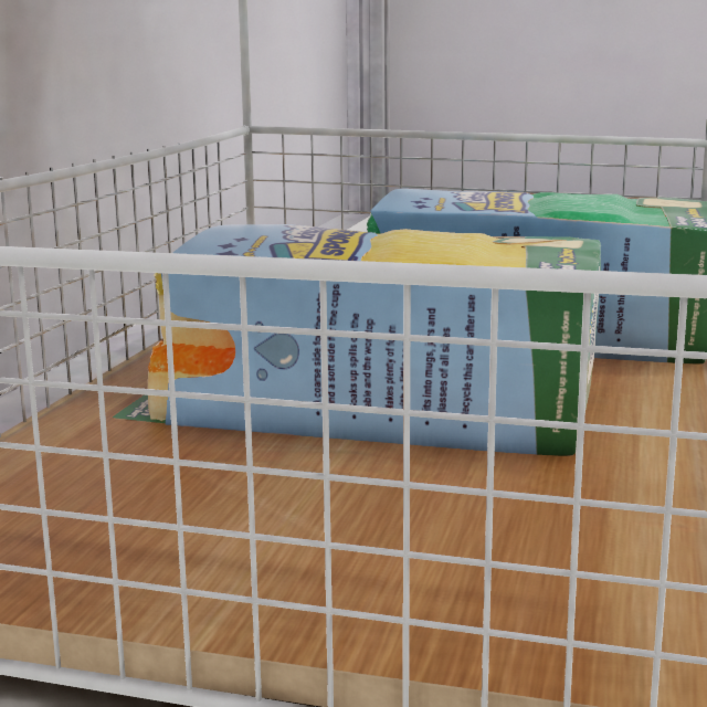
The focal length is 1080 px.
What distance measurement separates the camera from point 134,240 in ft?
1.731

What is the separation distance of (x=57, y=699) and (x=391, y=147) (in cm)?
75.6

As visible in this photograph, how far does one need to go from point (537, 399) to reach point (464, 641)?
0.313 ft

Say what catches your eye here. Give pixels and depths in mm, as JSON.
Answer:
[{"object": "wire shelf", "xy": [466, 592], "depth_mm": 206}]

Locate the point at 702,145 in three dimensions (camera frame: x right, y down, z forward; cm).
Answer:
(13.4, -8.0, 41.4)

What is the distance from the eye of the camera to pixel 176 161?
1.869 feet

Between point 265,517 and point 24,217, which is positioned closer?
point 265,517

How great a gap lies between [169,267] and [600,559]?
0.359ft

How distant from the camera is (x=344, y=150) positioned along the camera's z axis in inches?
34.90

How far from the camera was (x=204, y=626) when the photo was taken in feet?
0.639

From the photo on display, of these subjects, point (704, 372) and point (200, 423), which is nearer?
point (200, 423)

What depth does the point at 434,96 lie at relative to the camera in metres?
0.893

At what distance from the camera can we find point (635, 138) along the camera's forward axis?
42.0 cm

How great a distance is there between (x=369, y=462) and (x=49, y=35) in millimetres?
266

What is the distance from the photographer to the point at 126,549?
0.740ft

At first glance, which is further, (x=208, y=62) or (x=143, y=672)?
(x=208, y=62)

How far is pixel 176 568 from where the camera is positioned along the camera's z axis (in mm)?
217

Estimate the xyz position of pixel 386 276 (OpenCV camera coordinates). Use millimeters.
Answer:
(5, -11, 157)
